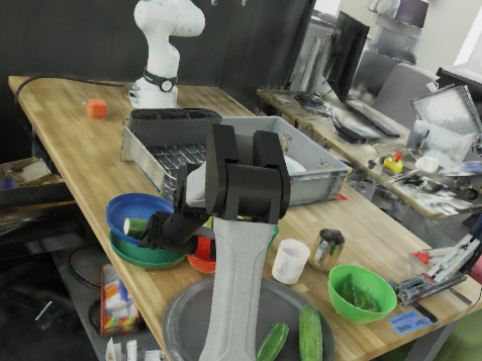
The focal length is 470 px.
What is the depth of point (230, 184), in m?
0.532
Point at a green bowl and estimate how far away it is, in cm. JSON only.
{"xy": [375, 287], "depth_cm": 110.1}
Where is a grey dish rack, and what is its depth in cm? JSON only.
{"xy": [149, 161], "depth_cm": 123.3}
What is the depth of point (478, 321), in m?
1.829
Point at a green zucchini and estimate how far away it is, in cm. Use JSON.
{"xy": [310, 336], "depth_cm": 91.2}
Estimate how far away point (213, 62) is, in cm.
222.3
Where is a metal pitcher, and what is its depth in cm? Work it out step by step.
Position in the image: (321, 257)
Edge pixels: (319, 268), (334, 229)
Size in pixels = sqrt((334 - 319)**2 + (268 - 229)**2) = 42 px
True size ~ 11.0 cm
Depth = focal length * true size / size in pixels = 470 * 11.0 / 42 = 123.1 cm
